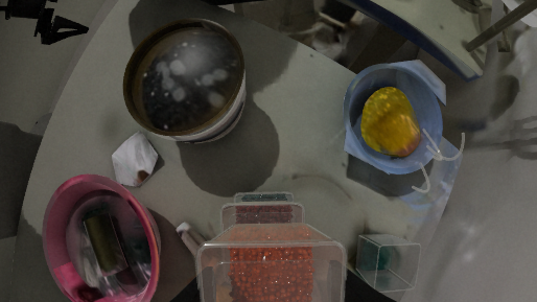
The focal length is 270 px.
Question: By how much, and which way, is the blue bowl at column 409, row 82 off to the side of the gripper (centimetres)?
Answer: right 15.8 cm

Question: By how much, and which way, is the thread stand at column 489, row 33 off to the side of the gripper (centimetres)?
Answer: right 29.3 cm

Question: By how much, and which way, is the small white block at column 133, row 159 off to the side of the gripper (centimetres)?
Answer: left 15.4 cm

Question: By how much, and which way, is the clear box at column 401, row 261 off to the side of the gripper (centimetres)?
Answer: right 14.7 cm

